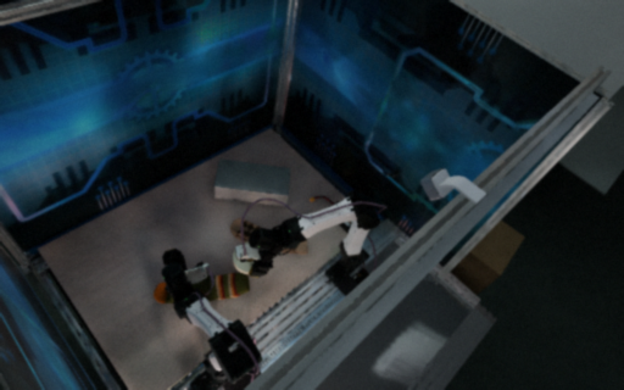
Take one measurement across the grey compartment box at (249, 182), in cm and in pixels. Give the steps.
Physical size ≈ 30.4 cm
Endpoints: (215, 178), (288, 187)
Size in pixels = √((288 − 215)² + (187 − 178)²) = 74 px
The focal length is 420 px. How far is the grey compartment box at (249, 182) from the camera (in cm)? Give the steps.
Distance from the camera = focal length × physical size ÷ size in pixels = 420 × 30.4 ÷ 74 = 172.5 cm
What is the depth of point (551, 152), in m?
1.147
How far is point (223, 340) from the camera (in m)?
1.039
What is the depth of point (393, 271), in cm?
56.8
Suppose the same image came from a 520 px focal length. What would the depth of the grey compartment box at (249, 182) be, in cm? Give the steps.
Distance from the camera = focal length × physical size ÷ size in pixels = 520 × 30.4 ÷ 74 = 213.6 cm
